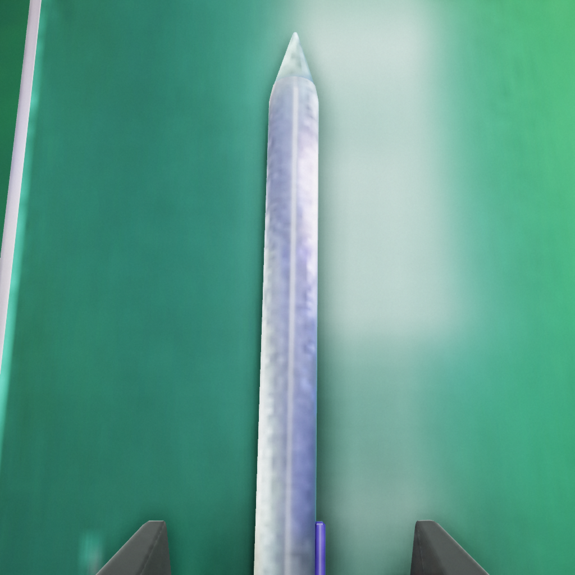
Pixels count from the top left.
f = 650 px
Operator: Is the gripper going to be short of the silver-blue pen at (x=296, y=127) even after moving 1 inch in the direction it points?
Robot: Yes
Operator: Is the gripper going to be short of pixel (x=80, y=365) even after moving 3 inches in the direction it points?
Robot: No
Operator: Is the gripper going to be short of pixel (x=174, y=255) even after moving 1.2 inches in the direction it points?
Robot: Yes
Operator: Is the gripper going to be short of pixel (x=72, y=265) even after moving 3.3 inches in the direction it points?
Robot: No
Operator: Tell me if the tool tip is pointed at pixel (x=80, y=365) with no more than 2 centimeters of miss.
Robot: No
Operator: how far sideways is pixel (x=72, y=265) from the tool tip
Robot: Left 44 millimeters
